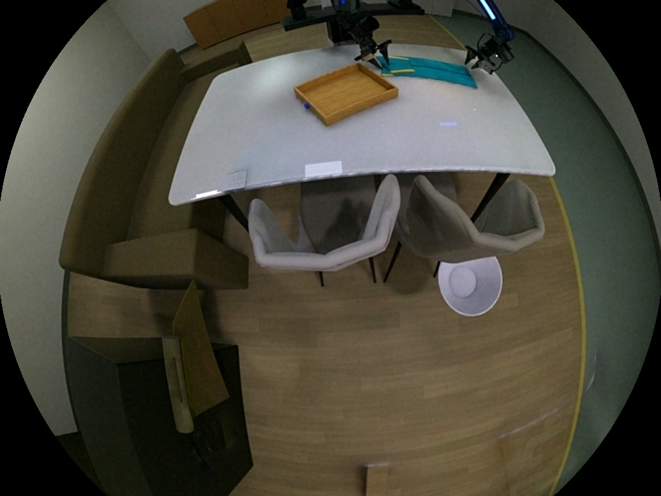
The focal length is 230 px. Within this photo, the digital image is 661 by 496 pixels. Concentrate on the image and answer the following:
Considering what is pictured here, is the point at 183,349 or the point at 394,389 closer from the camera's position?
the point at 183,349

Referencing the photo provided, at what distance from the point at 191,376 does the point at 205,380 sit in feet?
0.323

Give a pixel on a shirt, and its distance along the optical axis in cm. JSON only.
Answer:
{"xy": [421, 65], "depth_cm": 68.6}

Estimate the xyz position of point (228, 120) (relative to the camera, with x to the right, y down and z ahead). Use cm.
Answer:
(-38.5, -48.3, 72.0)

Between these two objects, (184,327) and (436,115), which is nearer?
(436,115)

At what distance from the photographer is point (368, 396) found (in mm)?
1063

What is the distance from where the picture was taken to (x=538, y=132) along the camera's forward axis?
1367mm

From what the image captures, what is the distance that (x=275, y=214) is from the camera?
1.424 metres

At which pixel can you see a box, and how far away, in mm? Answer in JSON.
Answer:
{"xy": [346, 88], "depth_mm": 680}

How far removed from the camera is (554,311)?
99.5 centimetres

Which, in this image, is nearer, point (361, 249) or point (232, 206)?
point (361, 249)

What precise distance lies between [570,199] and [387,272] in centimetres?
185.9

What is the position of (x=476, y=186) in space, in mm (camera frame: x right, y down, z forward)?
(991, -414, 1305)

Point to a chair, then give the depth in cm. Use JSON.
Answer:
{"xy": [509, 230], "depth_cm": 43.1}

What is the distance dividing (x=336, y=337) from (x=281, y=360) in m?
0.348

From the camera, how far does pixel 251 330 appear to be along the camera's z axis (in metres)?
1.243

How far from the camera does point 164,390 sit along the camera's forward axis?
1.921 ft

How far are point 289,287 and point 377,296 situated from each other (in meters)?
0.495

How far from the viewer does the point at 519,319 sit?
1040 millimetres

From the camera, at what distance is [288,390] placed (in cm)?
112.2
